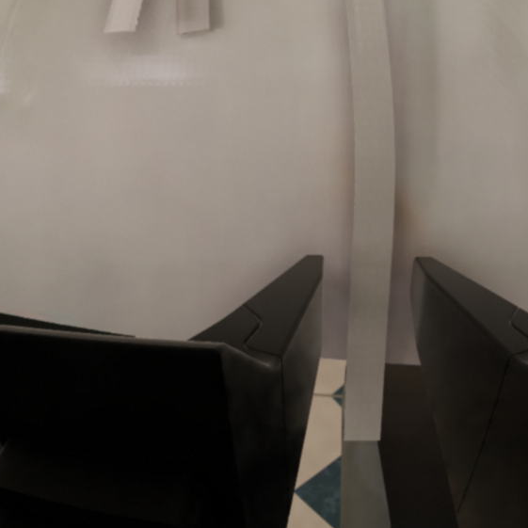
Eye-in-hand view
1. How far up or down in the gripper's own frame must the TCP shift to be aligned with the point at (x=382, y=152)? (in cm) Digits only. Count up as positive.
2.8
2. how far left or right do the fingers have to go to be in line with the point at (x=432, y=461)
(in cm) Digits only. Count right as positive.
3.2
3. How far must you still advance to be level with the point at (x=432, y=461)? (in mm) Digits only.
16
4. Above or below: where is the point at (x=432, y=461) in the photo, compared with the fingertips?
below
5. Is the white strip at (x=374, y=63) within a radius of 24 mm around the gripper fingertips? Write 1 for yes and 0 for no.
0
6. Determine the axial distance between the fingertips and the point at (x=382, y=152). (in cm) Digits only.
0.9
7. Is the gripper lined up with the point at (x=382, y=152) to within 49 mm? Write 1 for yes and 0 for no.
1
